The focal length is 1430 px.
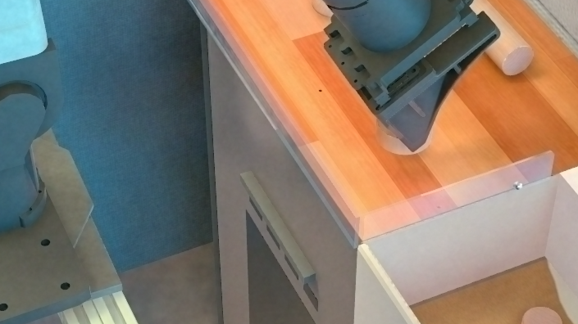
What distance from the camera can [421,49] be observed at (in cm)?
94.6

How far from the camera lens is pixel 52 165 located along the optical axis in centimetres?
97.0

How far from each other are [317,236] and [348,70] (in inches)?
8.96

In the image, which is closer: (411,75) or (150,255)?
(411,75)

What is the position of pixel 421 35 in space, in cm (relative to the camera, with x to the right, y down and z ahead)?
(8.8, -8.4, 94.7)

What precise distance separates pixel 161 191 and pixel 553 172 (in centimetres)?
67.2

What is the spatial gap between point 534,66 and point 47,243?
1.451 ft

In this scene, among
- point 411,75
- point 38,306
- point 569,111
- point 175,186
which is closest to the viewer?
point 38,306

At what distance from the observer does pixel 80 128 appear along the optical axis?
1.52 meters

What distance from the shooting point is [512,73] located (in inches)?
44.84

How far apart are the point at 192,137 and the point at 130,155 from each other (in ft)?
0.24

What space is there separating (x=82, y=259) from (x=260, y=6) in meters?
0.37

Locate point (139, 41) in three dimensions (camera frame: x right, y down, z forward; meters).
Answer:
(-0.150, -0.122, 1.438)

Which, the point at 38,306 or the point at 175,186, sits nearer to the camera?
the point at 38,306

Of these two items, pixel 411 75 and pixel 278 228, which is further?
pixel 278 228

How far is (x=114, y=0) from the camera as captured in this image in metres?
1.38

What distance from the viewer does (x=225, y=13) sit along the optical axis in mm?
1199

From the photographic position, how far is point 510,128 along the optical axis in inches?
43.28

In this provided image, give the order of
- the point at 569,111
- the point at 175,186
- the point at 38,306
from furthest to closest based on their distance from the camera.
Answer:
1. the point at 175,186
2. the point at 569,111
3. the point at 38,306

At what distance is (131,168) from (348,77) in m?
0.67

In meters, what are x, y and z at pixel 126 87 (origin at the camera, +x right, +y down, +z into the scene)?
(-0.169, -0.077, 1.490)

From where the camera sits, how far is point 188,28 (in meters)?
1.46

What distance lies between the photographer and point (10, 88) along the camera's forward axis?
833 mm
